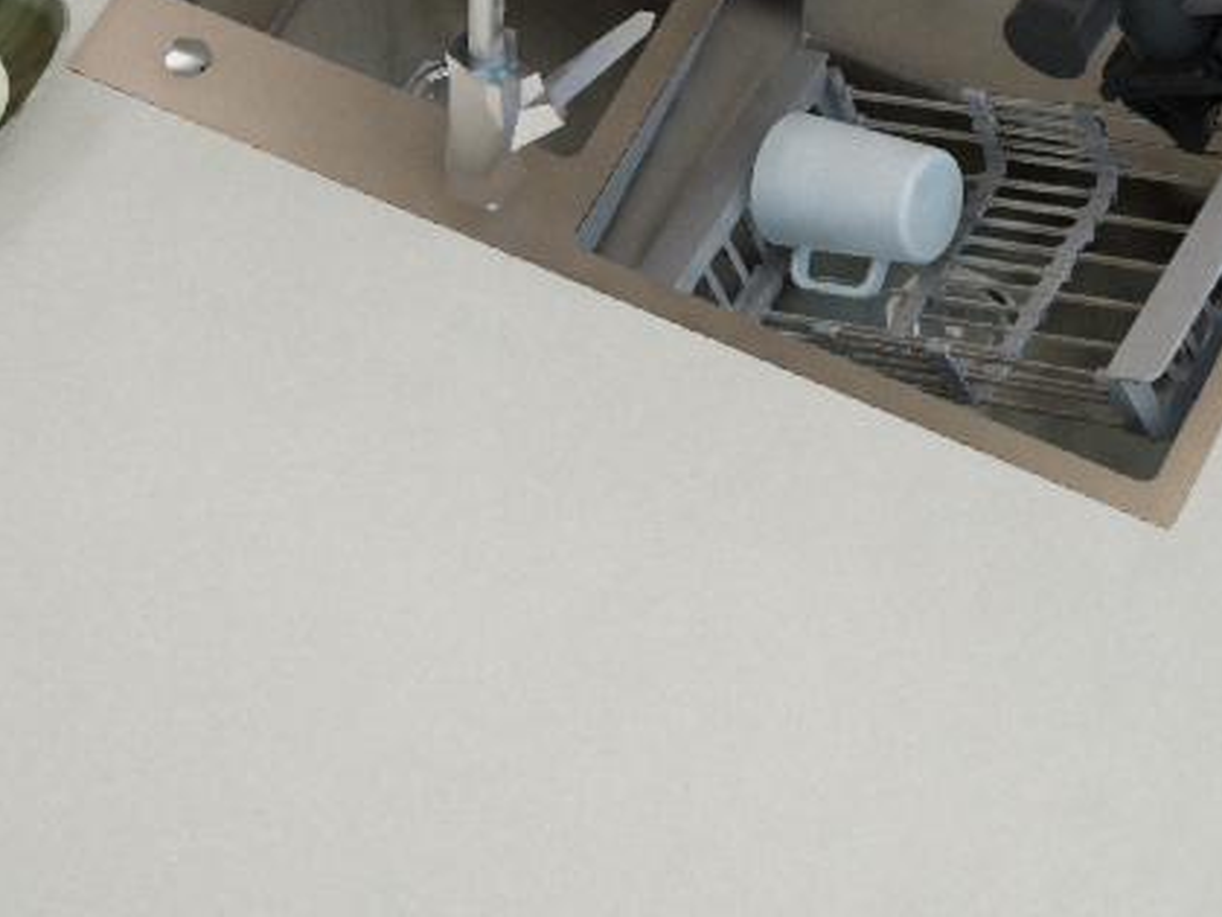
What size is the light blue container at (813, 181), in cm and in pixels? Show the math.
Physical size ≈ 13.3 cm
Opposite edges: (750, 187), (951, 237)
Size in pixels = √((951 − 750)² + (237 − 187)²) = 207 px
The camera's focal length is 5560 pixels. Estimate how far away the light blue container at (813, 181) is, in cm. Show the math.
Depth = focal length × physical size ÷ size in pixels = 5560 × 13.3 ÷ 207 = 357.2 cm
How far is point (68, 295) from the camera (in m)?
3.375
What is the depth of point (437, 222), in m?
3.411
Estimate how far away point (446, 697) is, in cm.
321.1
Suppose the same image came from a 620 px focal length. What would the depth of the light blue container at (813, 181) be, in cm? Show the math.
Depth = focal length × physical size ÷ size in pixels = 620 × 13.3 ÷ 207 = 39.8 cm
